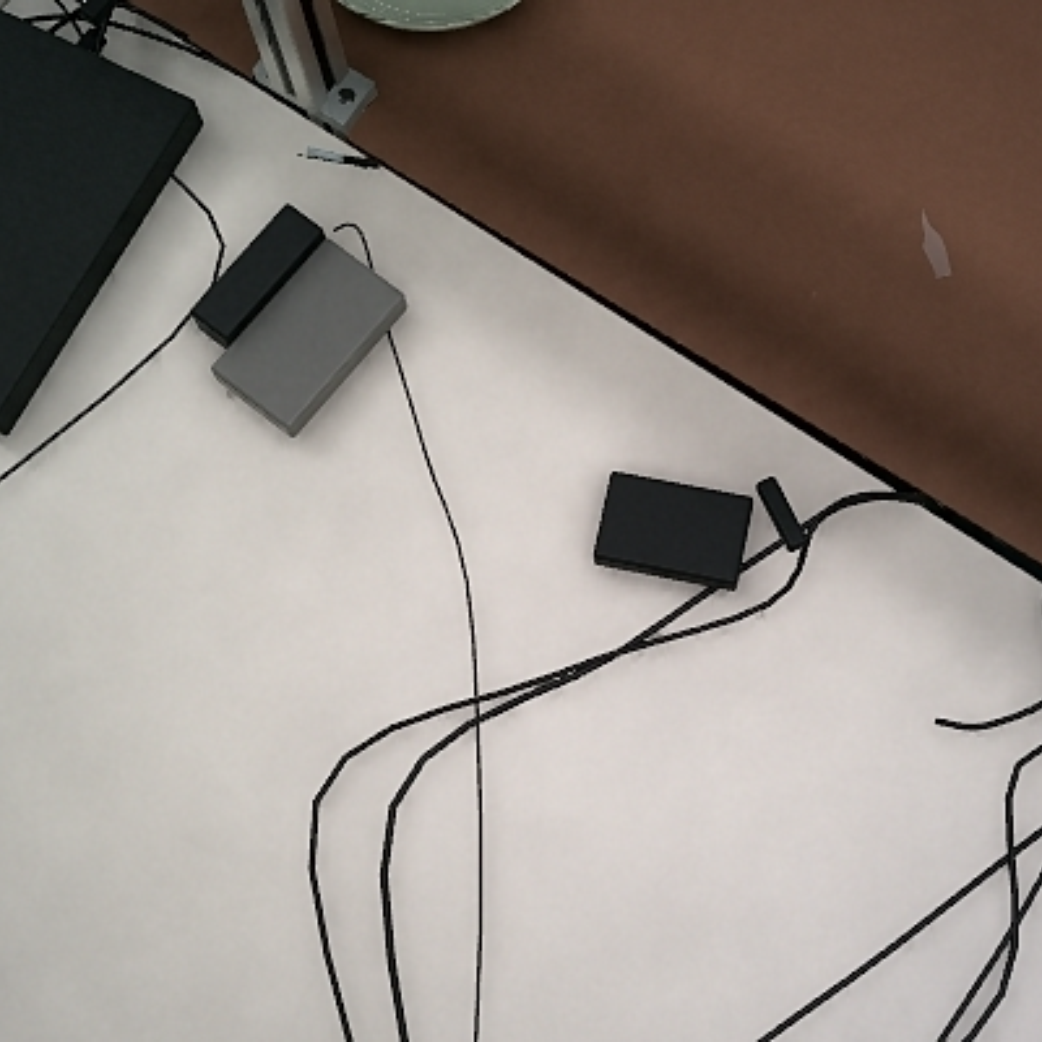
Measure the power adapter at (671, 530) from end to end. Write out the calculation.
Actual span ~ 9.2 cm
Edges: (602, 517), (744, 544)
Apparent span = sqrt((744 - 602)**2 + (544 - 517)**2) = 145 px
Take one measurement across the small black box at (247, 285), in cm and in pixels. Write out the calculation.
Actual span ~ 10.2 cm
Edges: (205, 333), (307, 219)
Apparent span = sqrt((307 - 205)**2 + (333 - 219)**2) = 153 px
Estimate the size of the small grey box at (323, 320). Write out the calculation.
Actual span ~ 12.2 cm
Edges: (249, 406), (370, 268)
Apparent span = sqrt((370 - 249)**2 + (406 - 268)**2) = 184 px
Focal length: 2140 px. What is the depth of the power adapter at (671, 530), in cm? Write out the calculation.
Distance = focal length * actual span / apparent span = 2140 * 9.2 / 145 = 135.8 cm
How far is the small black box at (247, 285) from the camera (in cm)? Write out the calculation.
Distance = focal length * actual span / apparent span = 2140 * 10.2 / 153 = 142.7 cm
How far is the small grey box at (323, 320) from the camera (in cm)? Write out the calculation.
Distance = focal length * actual span / apparent span = 2140 * 12.2 / 184 = 141.9 cm
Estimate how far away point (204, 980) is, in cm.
131.1
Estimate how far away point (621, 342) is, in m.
1.42
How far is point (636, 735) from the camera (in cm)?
134.5
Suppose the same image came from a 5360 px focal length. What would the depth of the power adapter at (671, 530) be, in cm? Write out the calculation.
Distance = focal length * actual span / apparent span = 5360 * 9.2 / 145 = 340.1 cm
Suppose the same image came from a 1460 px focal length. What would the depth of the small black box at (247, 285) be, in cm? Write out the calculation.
Distance = focal length * actual span / apparent span = 1460 * 10.2 / 153 = 97.3 cm
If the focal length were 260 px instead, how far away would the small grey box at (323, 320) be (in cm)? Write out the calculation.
Distance = focal length * actual span / apparent span = 260 * 12.2 / 184 = 17.2 cm
